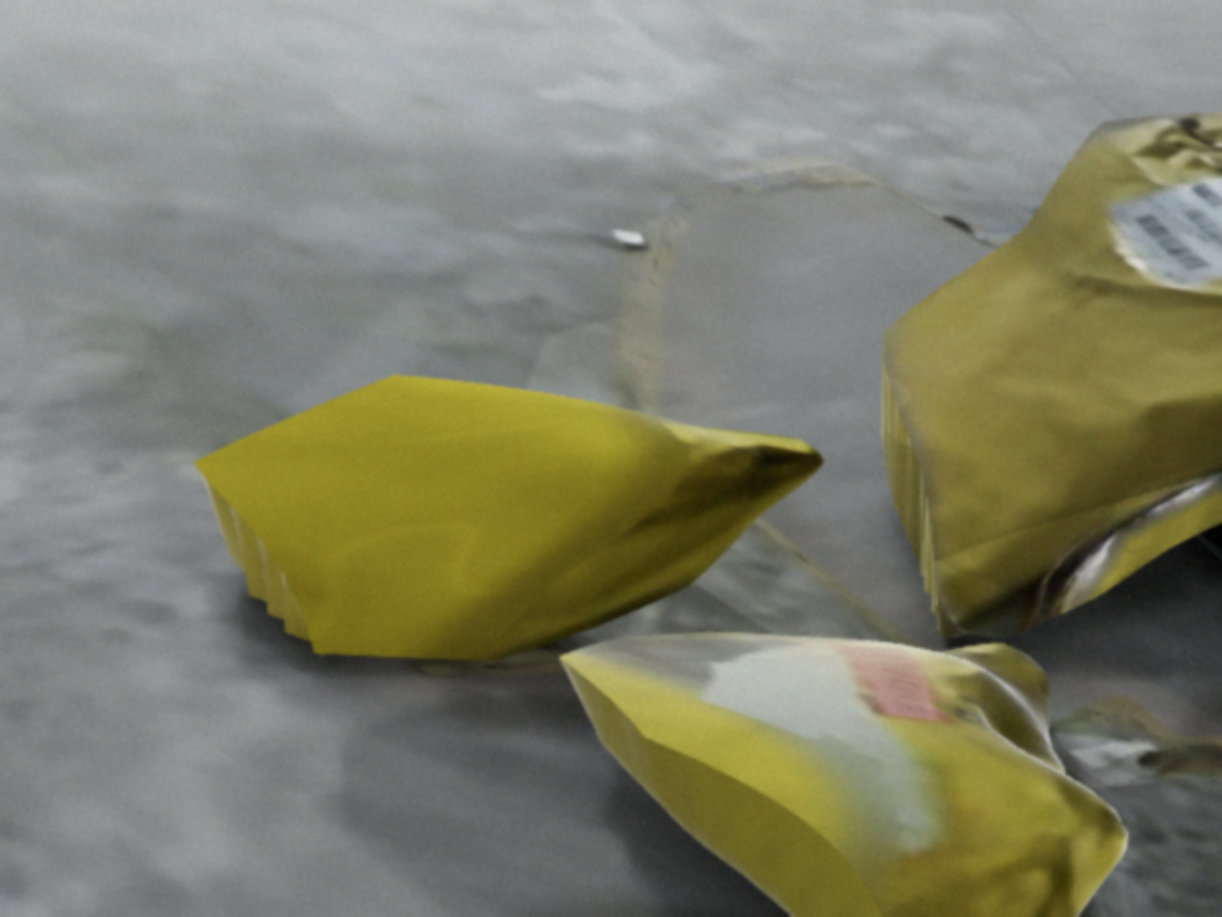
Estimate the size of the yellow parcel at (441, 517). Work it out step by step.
True size ≈ 28.9 cm
Opposite edges: (215, 512), (751, 525)
Size in the image = √((751 - 215)² + (525 - 512)²) = 536 px
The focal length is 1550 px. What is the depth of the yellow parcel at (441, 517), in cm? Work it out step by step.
Depth = focal length × true size / size in the image = 1550 × 28.9 / 536 = 83.6 cm
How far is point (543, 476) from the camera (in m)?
0.768
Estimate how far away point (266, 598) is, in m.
0.862
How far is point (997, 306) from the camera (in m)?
0.892
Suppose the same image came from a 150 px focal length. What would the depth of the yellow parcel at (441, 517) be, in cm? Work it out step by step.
Depth = focal length × true size / size in the image = 150 × 28.9 / 536 = 8.1 cm
